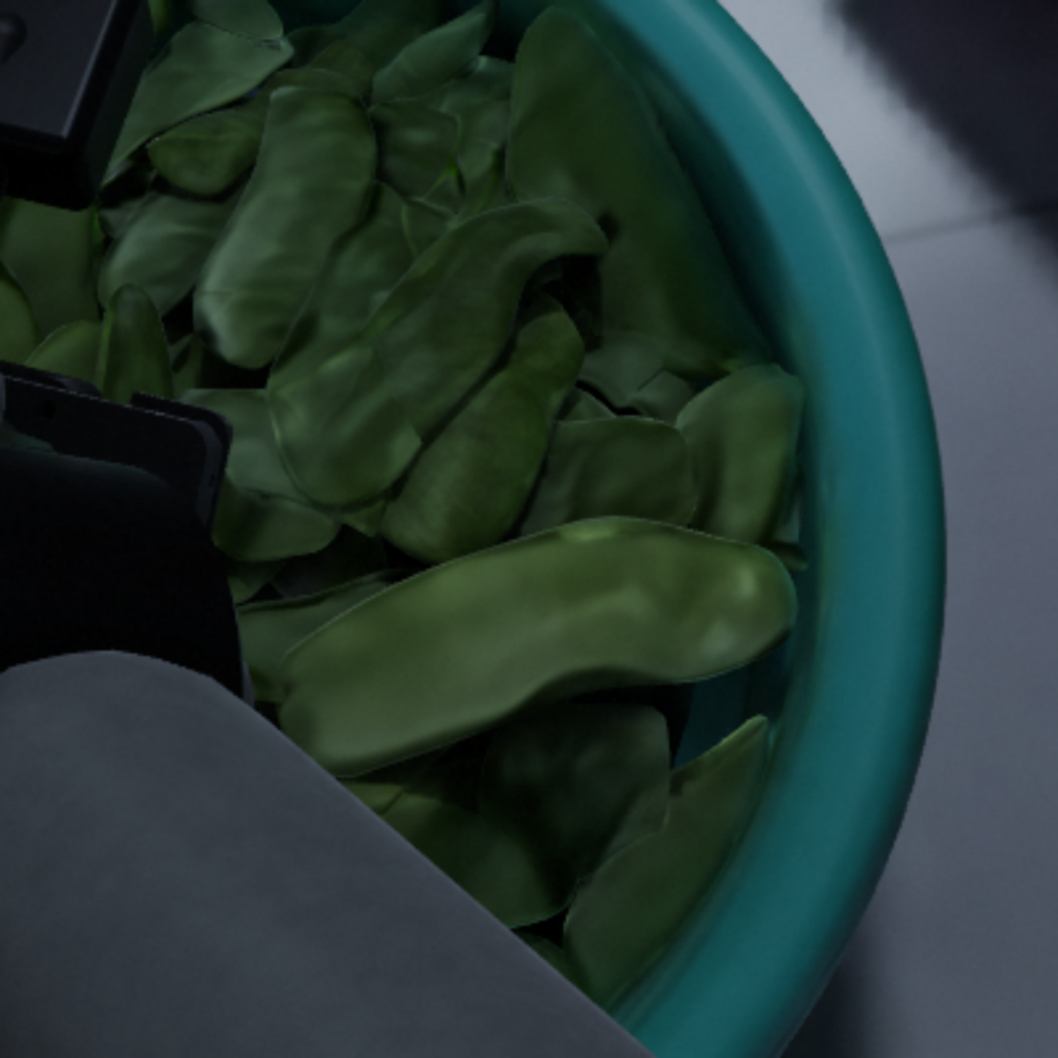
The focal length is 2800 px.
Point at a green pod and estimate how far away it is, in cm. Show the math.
Pixel: (559, 612)
Edges: (286, 699), (779, 561)
Apparent size = √((779 − 286)² + (699 − 561)²) = 512 px
Actual size ≈ 11.8 cm
Distance from the camera = focal length × actual size / apparent size = 2800 × 11.8 / 512 = 64.5 cm
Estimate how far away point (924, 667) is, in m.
0.63
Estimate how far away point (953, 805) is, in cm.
78.7
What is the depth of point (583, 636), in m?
0.62
